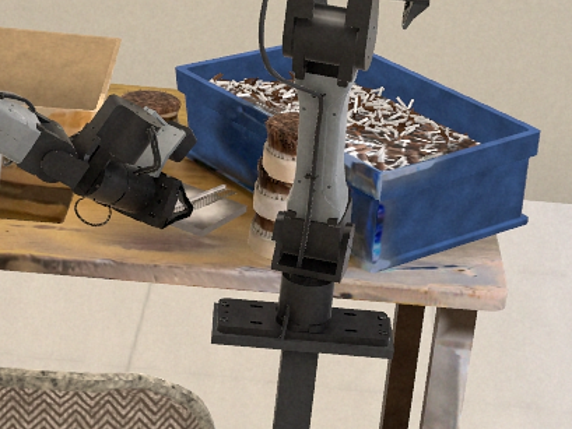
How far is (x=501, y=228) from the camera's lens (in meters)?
2.558

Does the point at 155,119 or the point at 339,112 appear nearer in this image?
the point at 339,112

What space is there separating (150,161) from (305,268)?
0.320 metres

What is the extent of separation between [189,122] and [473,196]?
1.393ft

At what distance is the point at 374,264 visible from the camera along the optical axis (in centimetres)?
241.7

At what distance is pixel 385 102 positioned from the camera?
2692 millimetres

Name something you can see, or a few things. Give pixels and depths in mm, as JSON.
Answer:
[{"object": "grey metal plate", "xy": [202, 225], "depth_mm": 2470}]

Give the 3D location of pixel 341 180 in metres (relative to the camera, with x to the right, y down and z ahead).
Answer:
(0.063, -0.038, 2.154)

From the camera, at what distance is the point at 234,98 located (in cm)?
255.4

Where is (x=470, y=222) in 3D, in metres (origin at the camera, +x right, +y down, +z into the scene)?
(0.242, 0.011, 2.522)

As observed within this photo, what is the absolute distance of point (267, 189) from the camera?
238.3 cm

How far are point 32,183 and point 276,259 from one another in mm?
406

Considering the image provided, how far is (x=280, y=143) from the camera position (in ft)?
7.701

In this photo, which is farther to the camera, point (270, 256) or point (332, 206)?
point (270, 256)

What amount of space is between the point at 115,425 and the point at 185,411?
0.230ft

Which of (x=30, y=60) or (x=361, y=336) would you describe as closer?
(x=361, y=336)

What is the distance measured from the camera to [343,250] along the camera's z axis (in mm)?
2177

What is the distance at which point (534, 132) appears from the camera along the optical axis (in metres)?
2.541
